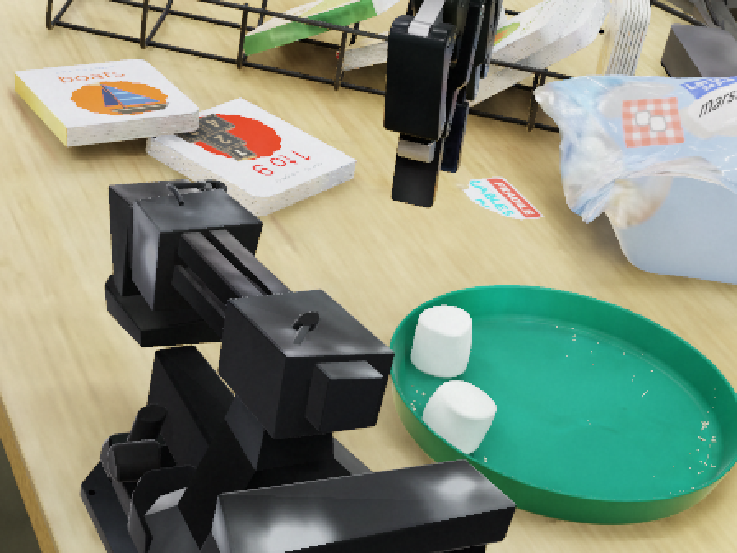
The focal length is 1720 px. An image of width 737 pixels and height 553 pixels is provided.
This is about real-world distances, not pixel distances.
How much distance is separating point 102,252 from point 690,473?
337 millimetres

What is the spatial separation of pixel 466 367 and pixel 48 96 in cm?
32.9

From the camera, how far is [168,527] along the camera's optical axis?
67.3cm

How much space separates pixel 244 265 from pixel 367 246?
0.30 m

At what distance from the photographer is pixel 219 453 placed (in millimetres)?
675

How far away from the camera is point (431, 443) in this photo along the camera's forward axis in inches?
32.35

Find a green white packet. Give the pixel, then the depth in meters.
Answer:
(336,9), 1.134 meters

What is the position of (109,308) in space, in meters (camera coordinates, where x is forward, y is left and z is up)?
(0.787, 0.119, -0.015)

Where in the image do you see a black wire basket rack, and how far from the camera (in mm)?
(339, 84), 1174 mm

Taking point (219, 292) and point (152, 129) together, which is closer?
point (219, 292)

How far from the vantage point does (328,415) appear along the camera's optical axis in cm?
61.9

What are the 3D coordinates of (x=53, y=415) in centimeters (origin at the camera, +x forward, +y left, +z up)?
(81.0, 15.0, -6.6)

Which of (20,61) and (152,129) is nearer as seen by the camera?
(152,129)

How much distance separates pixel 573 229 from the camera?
1.06 meters

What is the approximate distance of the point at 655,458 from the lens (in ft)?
2.83

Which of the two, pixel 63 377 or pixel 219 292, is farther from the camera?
pixel 63 377

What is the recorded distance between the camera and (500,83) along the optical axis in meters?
1.15

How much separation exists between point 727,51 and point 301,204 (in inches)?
16.17

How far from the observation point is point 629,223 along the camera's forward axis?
3.306 ft
